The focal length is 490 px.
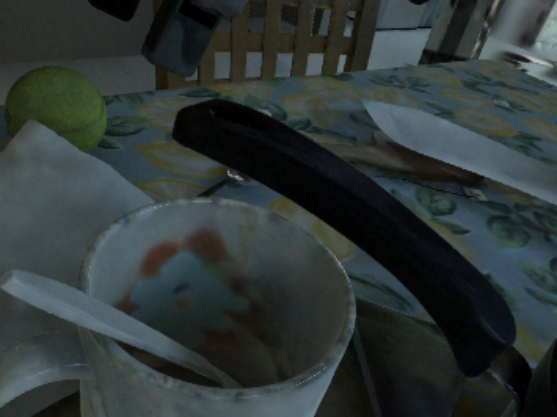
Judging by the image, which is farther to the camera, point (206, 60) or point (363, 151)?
point (206, 60)

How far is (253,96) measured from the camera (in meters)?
0.529

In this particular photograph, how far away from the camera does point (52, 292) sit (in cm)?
9.9

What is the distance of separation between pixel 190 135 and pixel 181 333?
0.088m

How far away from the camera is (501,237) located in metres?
0.400

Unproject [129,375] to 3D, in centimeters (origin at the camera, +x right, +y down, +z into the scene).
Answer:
(-3.6, 4.0, 11.7)

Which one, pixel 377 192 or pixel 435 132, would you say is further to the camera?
pixel 435 132

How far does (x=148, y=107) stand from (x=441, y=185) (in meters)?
0.280

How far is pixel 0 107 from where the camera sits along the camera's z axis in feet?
1.293

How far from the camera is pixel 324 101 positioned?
56.2cm

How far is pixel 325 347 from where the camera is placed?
0.536 ft

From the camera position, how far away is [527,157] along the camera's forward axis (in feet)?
1.808

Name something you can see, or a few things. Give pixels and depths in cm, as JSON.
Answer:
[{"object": "flat pale pointed slab", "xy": [422, 127], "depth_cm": 50.8}, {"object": "white plastic knife", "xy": [82, 306], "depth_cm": 10.7}]

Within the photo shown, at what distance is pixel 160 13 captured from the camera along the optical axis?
0.574 ft

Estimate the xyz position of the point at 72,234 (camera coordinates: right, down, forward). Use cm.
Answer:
(-10.9, 1.4, 25.4)

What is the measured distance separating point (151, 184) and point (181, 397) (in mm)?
253

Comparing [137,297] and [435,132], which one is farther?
[435,132]

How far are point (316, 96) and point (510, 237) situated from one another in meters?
0.268
